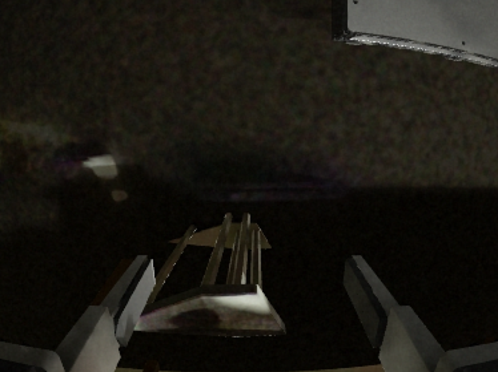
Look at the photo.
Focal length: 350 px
| three-part fingertip move to the pale slatted stand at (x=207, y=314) | Left 0.07 m, down 0.26 m and forward 0.34 m. |
| three-part fingertip move to the spot at (x=266, y=319) | Right 0.03 m, down 0.27 m and forward 0.34 m. |
| three-part fingertip move to the spot at (x=256, y=295) | Right 0.01 m, down 0.22 m and forward 0.34 m. |
| three-part fingertip move to the spot at (x=250, y=298) | Right 0.00 m, down 0.23 m and forward 0.34 m. |
